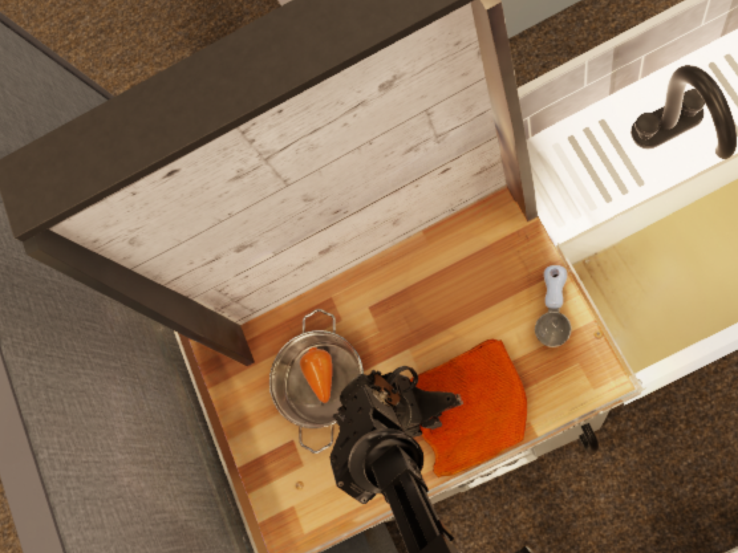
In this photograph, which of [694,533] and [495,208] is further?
[694,533]

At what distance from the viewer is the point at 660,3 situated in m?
1.401

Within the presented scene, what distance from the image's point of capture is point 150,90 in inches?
20.46

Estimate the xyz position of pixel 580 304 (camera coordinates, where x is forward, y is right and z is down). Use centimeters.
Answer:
(77.4, 21.0, 2.8)

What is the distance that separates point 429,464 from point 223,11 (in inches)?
46.28

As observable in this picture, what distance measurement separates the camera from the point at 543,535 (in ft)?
3.998

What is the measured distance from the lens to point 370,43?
490 millimetres

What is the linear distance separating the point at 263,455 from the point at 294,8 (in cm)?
47.0

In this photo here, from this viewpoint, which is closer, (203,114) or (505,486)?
(203,114)

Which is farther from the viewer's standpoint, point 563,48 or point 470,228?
point 563,48

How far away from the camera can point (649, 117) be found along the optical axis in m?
0.772

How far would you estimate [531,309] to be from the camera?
0.784 m

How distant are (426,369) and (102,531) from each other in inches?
13.12

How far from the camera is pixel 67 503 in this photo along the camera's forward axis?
1.970 feet

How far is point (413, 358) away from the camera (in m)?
0.800

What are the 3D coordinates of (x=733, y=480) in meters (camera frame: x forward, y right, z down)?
(1.173, 0.553, 0.310)

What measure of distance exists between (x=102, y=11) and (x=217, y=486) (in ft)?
4.054
